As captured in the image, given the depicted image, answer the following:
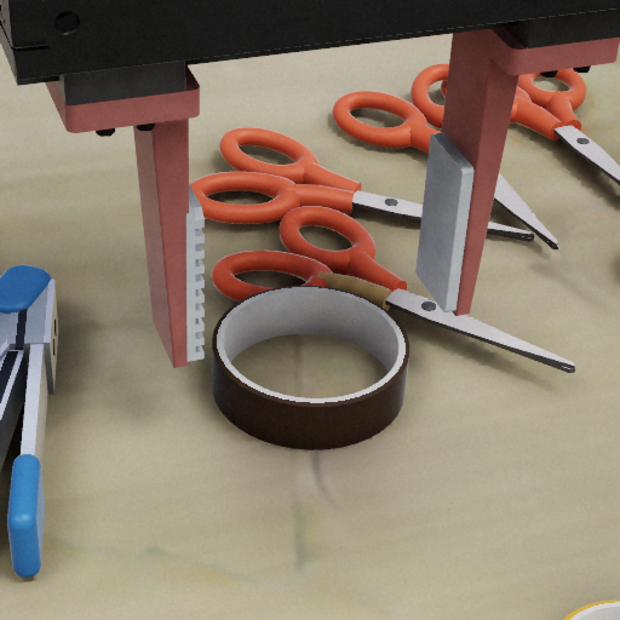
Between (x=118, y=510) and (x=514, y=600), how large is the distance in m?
0.090

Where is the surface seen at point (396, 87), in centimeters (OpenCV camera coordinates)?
(3.0, -7.6, 49.1)

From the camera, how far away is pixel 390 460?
338 millimetres

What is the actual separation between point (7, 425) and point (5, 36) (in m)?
0.102

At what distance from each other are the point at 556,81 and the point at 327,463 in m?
0.218

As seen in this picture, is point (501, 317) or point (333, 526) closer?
point (333, 526)

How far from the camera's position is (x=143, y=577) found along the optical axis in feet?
0.999

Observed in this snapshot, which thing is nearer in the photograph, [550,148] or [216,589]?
[216,589]

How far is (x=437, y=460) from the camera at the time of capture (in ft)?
1.112

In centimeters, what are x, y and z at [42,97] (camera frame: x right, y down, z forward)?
(-8.8, -7.0, 47.3)

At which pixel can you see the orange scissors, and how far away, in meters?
(350, 271), 0.391 meters

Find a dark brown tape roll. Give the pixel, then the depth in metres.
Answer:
[281, 420], 0.335 metres

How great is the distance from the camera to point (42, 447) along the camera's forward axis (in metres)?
0.332

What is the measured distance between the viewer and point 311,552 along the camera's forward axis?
1.026 ft

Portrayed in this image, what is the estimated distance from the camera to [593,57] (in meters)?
0.306

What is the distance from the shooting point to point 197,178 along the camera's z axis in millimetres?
436

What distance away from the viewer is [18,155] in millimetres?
442

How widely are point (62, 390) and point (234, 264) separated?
64 mm
